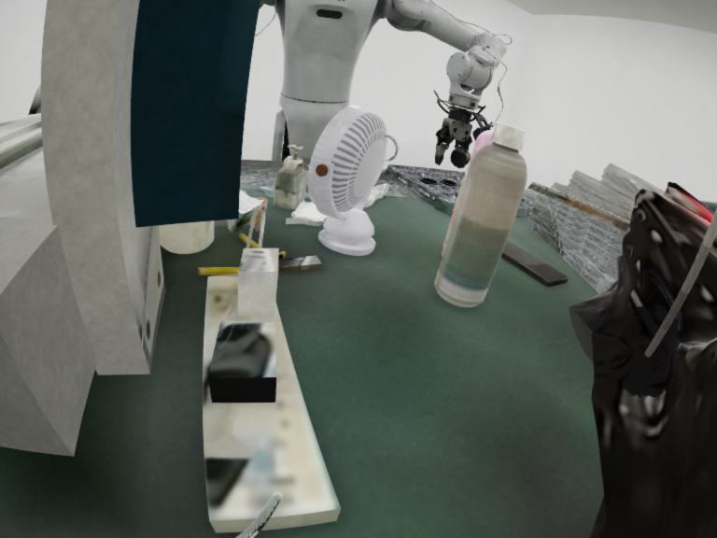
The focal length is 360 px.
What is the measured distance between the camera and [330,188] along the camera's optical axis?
42.4 cm

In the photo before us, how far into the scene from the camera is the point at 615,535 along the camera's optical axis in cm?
13.3

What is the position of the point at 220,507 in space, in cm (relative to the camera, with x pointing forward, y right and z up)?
(15.9, -7.8, -13.5)

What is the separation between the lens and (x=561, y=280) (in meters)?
0.552

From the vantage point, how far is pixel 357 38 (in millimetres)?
854

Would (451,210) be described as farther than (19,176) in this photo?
Yes

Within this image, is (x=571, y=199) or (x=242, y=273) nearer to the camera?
(x=242, y=273)

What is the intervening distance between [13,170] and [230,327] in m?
0.303

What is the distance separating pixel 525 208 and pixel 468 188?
587mm

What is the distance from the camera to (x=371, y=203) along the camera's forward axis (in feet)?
2.354

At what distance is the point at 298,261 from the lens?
1.489 feet

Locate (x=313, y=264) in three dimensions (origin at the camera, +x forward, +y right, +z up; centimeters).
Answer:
(45.3, -5.8, 0.5)

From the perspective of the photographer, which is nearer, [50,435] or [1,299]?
[1,299]

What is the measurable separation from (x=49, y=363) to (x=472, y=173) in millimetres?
415

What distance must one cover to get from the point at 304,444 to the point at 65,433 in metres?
0.157

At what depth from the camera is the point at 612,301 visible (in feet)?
1.043

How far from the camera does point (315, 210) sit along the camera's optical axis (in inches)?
24.21
